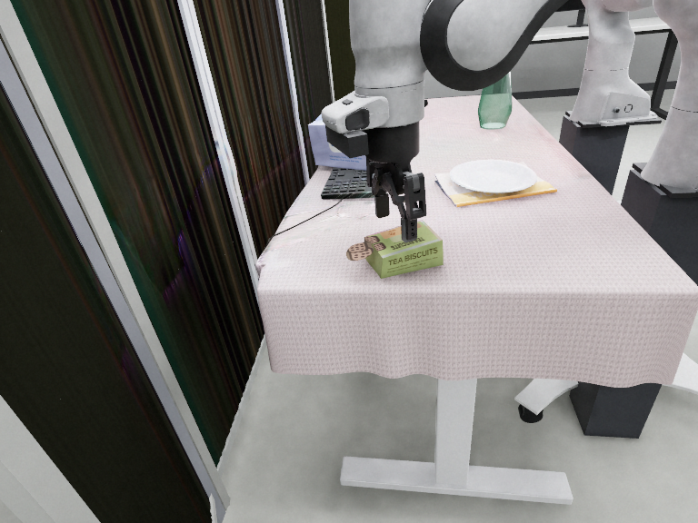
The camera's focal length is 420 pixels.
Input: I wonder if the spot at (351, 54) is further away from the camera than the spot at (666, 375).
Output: Yep
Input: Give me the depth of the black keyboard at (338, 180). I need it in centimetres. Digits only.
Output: 97.5
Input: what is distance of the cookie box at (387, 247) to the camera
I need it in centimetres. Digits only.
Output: 63.1
